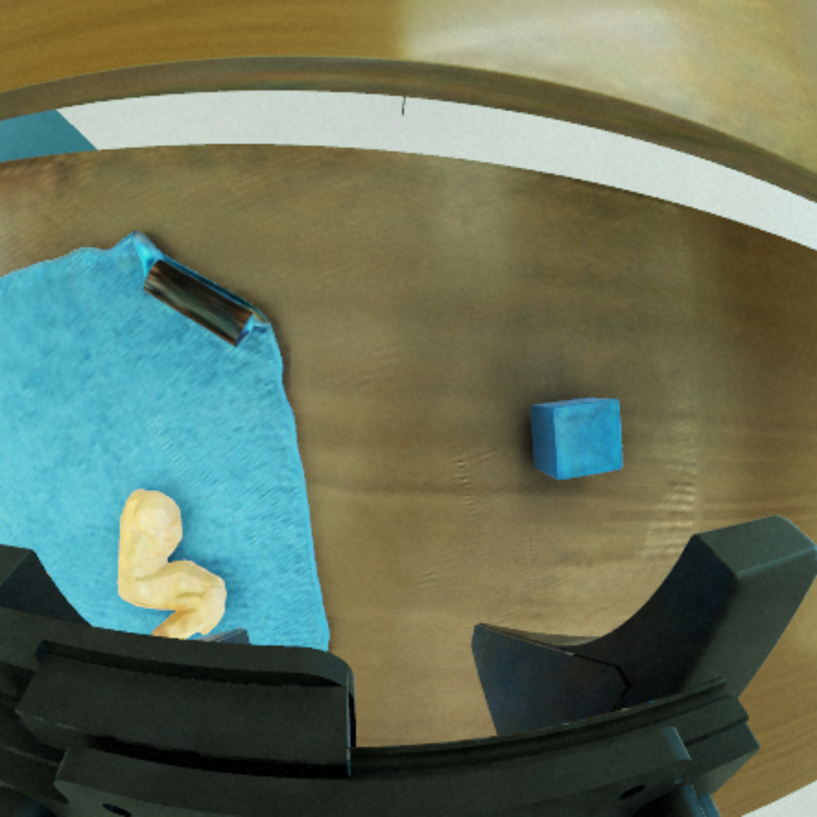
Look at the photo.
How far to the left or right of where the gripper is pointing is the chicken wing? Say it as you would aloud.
Ninety-four millimetres to the left
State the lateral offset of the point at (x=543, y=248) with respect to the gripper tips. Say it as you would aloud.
Eighty-four millimetres to the right
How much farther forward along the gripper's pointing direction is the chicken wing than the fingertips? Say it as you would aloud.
Forty-four millimetres
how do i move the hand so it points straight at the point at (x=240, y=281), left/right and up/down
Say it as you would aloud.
Fifty-one millimetres to the left and ninety-nine millimetres up
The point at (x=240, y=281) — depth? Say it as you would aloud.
Two hundred nine millimetres
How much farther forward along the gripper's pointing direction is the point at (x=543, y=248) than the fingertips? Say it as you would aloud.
One hundred four millimetres
